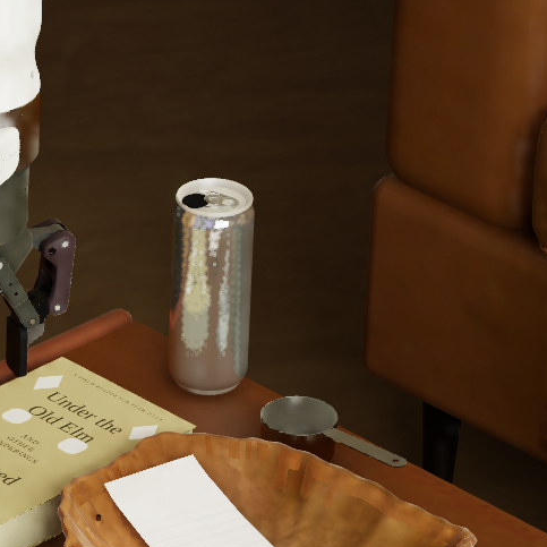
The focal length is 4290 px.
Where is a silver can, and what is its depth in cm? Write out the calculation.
Pixel: (219, 333)
Endpoints: (205, 395), (215, 179)
Size in the image = √((215 − 205)² + (395 − 179)²) = 216 px
True size ≈ 15.6 cm
Distance from the camera = focal length × true size ÷ size in the image = 4290 × 15.6 ÷ 216 = 309.8 cm
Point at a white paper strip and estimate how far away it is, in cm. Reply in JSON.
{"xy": [165, 498], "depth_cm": 289.5}
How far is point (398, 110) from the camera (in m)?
3.601
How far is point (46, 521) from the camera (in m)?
2.905
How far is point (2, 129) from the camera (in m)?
2.709
